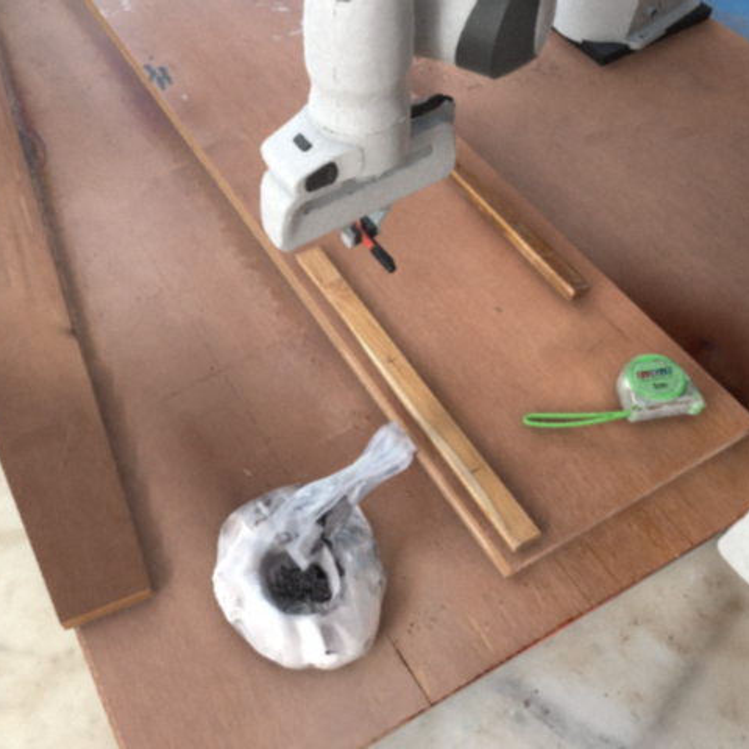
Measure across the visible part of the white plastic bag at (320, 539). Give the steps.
Actual size: about 15.1 cm
Edges: (227, 518), (377, 552)
Size in pixels = sqrt((377 - 227)^2 + (552 - 518)^2) = 154 px
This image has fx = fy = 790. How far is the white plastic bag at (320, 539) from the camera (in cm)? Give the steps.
Depth = focal length * actual size / size in pixels = 790 * 15.1 / 154 = 77.5 cm
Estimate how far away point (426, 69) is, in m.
1.197
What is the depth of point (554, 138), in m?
1.094
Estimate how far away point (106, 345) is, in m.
0.960
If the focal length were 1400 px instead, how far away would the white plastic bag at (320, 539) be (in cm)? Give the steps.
Depth = focal length * actual size / size in pixels = 1400 * 15.1 / 154 = 137.3 cm
